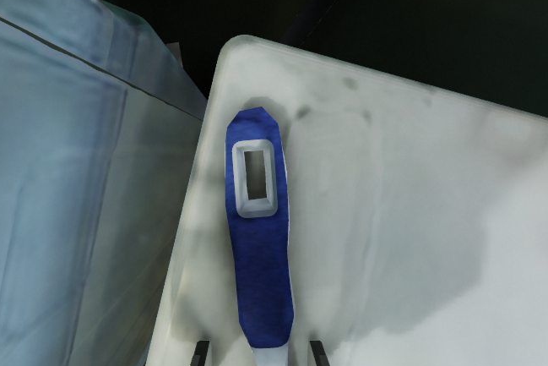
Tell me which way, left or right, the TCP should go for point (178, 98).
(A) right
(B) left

B

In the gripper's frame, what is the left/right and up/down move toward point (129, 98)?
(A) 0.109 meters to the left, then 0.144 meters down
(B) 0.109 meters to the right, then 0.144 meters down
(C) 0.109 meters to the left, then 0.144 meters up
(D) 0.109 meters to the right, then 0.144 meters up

C

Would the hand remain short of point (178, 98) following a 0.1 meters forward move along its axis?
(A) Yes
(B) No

A

